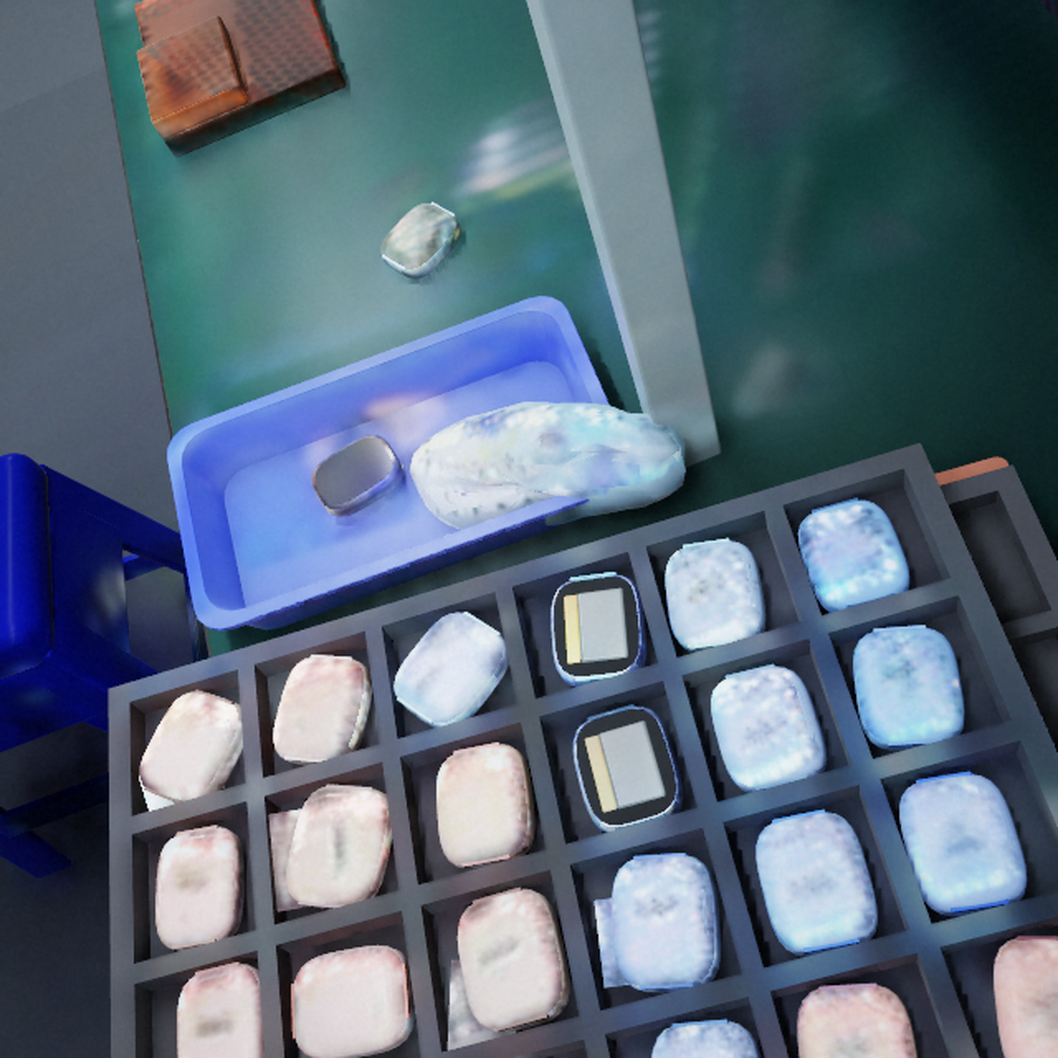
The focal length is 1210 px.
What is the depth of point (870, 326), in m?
0.745
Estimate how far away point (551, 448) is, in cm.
68.6
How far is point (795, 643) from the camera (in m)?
0.556
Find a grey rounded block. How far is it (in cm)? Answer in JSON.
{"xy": [339, 493], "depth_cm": 75.6}
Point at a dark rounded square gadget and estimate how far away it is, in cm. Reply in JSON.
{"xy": [614, 642], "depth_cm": 57.9}
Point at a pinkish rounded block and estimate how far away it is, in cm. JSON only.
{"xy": [202, 752], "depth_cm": 60.0}
